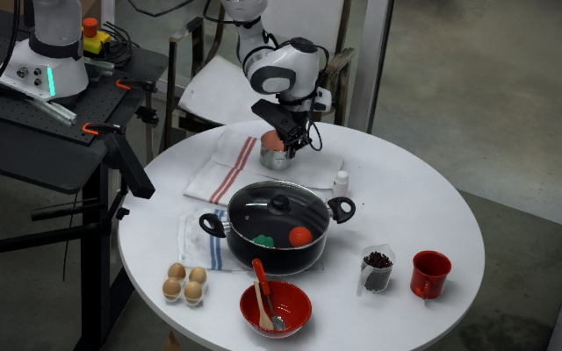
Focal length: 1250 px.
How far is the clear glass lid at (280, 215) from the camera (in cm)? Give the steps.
Actual size ≈ 24.2 cm
Endpoints: (227, 215), (329, 215)
Size in the image = 329 - 227 = 102 px
Distance = focal length × actual size / size in the image = 1250 × 24.2 / 102 = 296.6 cm
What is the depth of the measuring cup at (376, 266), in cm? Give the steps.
Actual size ≈ 11.2 cm
Endpoints: (374, 292), (379, 244)
Size in the image = √((379 - 374)² + (292 - 244)²) = 48 px
Distance = focal length × actual size / size in the image = 1250 × 11.2 / 48 = 291.7 cm
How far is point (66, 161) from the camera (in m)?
2.908
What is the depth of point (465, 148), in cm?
460.1
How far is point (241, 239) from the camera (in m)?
2.897
